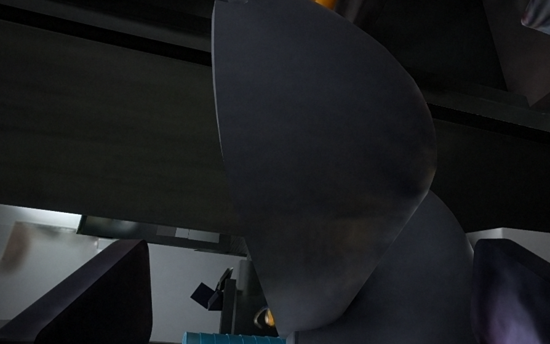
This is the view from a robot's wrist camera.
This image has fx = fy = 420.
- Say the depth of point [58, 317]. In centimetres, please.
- 5.4 cm.
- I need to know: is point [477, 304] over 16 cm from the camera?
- No.
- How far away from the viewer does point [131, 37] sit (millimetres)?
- 550 mm.
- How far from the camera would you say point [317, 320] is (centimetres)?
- 13.8 cm.
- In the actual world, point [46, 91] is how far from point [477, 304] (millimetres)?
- 658 mm.
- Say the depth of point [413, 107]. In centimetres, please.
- 4.6 cm.
